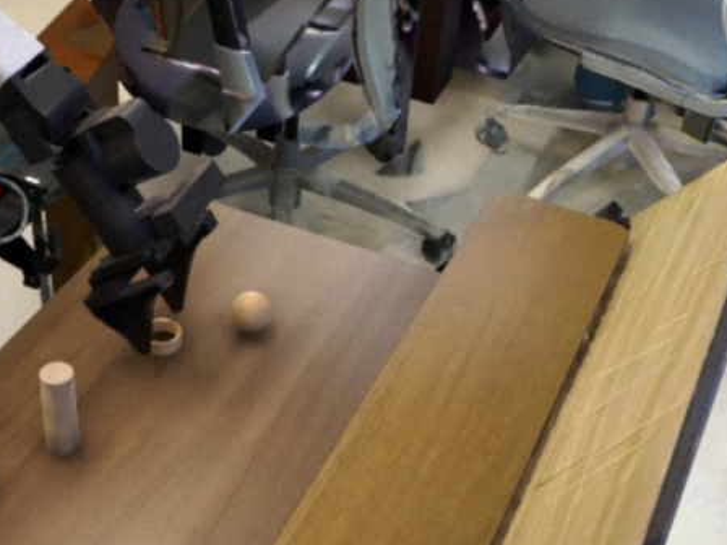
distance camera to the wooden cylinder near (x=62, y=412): 3.7ft
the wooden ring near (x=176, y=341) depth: 4.2ft
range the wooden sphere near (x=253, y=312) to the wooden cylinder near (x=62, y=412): 0.8ft
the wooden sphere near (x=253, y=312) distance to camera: 4.3ft
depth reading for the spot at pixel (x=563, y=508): 3.1ft
